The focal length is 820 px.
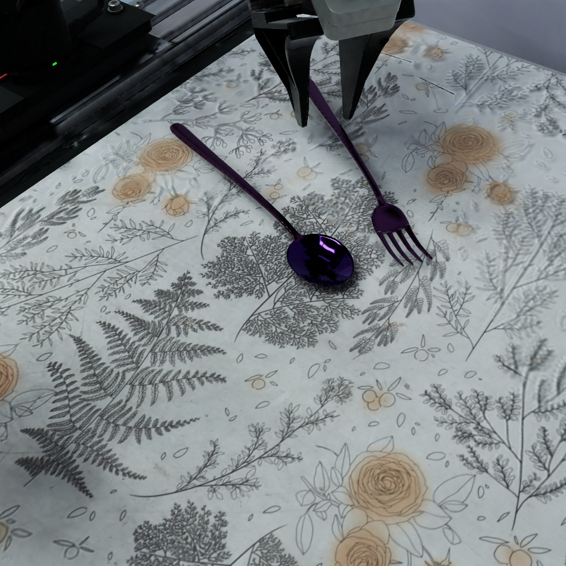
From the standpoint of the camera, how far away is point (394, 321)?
0.490 m

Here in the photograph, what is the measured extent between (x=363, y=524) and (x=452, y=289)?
0.164 meters

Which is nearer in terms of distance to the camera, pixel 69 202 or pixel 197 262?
pixel 197 262

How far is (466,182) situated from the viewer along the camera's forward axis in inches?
22.36

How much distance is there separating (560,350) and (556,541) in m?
0.117

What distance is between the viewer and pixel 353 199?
56.2 centimetres

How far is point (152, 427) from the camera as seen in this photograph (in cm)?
45.0

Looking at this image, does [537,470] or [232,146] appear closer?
[537,470]

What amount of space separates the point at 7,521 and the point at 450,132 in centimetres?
39.9

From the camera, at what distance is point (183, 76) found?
0.696 meters

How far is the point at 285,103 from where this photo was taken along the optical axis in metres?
0.639

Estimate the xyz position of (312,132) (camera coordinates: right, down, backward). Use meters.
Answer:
(0.022, -0.113, -0.613)

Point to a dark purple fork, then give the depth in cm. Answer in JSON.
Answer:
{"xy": [388, 224], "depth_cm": 54.0}

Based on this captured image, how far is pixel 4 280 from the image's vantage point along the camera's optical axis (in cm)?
53.0

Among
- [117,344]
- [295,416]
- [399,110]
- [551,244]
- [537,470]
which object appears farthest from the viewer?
[399,110]

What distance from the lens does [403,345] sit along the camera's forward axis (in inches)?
18.81

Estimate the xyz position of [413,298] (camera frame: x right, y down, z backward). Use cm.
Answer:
(8.0, 1.0, -50.1)

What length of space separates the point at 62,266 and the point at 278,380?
0.561 feet

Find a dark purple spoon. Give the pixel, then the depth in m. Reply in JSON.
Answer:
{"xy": [331, 265], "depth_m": 0.521}
